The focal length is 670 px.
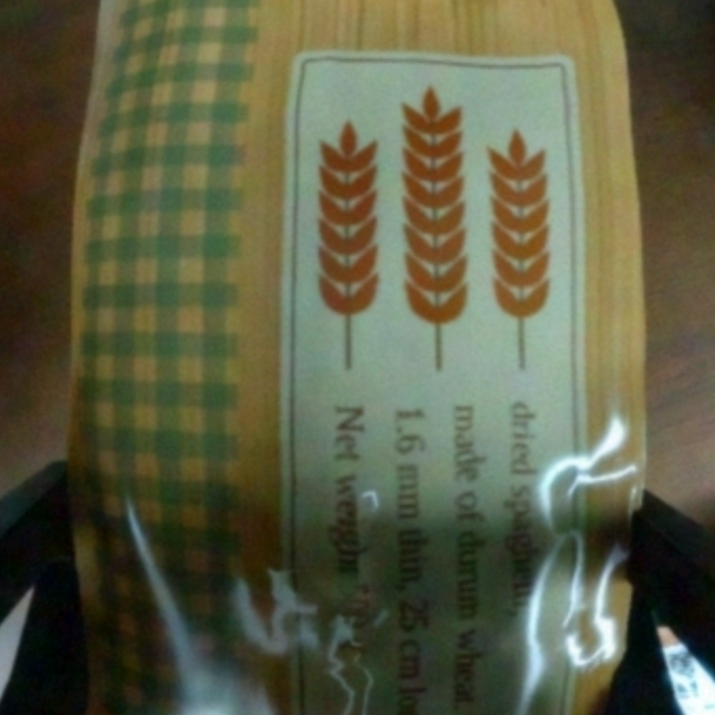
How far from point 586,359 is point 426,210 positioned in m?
0.026

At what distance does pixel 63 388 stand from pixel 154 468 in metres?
0.280

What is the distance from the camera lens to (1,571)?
0.068 m

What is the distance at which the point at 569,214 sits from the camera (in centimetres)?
7.6

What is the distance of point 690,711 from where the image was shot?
0.237 metres

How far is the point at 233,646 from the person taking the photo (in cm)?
7.9

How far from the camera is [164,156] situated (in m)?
0.079

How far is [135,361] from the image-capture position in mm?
80

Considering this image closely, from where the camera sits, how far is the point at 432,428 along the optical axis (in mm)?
74

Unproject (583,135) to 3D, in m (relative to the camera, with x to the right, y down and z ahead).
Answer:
(0.028, -0.027, 0.077)

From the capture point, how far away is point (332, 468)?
73mm

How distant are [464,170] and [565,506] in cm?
4.2

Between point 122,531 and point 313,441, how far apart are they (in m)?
0.030

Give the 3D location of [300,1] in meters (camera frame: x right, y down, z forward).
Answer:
(-0.008, -0.048, 0.081)

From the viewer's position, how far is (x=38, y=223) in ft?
1.106

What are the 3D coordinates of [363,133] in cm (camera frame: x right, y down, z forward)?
(0.1, -2.7, 7.7)
